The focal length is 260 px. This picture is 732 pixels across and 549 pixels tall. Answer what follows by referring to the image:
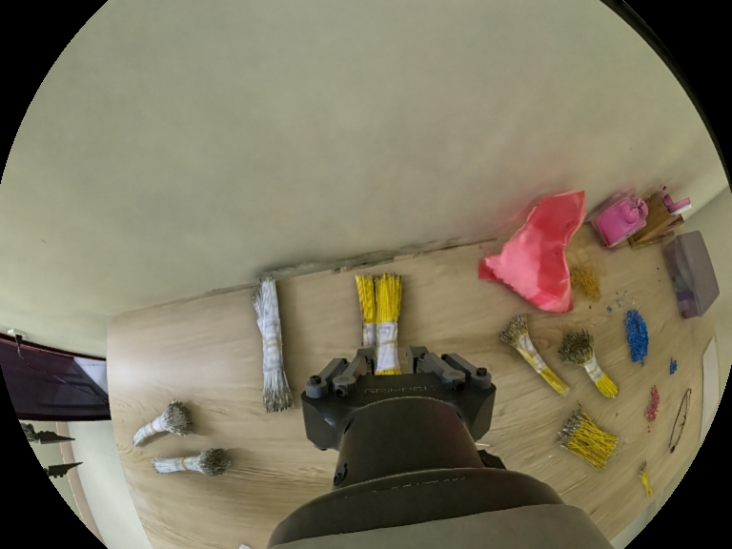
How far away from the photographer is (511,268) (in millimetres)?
276

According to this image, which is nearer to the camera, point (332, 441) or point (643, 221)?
point (332, 441)

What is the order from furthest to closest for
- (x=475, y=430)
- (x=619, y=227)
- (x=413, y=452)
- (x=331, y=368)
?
1. (x=619, y=227)
2. (x=331, y=368)
3. (x=475, y=430)
4. (x=413, y=452)

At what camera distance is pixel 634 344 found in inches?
9.46

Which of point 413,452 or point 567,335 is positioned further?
point 567,335

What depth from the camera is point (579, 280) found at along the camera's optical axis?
0.287 meters

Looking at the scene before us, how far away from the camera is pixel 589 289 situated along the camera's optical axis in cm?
27.7

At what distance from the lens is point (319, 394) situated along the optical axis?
0.106 m

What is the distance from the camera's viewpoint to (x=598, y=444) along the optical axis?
19.3 cm

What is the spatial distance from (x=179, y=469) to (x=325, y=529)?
365mm

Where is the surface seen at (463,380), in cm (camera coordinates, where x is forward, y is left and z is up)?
(10.7, -4.5, -4.9)

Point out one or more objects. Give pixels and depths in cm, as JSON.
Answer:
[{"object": "pink alarm clock", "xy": [628, 216], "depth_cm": 22.5}, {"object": "red plastic bag", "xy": [527, 252], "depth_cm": 25.4}]

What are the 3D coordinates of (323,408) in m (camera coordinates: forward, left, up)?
(0.099, 0.018, -0.056)

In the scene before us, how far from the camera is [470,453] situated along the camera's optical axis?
5.4cm

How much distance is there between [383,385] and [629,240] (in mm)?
529

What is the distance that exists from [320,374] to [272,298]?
185 mm

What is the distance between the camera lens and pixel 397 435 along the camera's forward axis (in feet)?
0.199

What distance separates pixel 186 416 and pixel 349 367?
0.291 meters
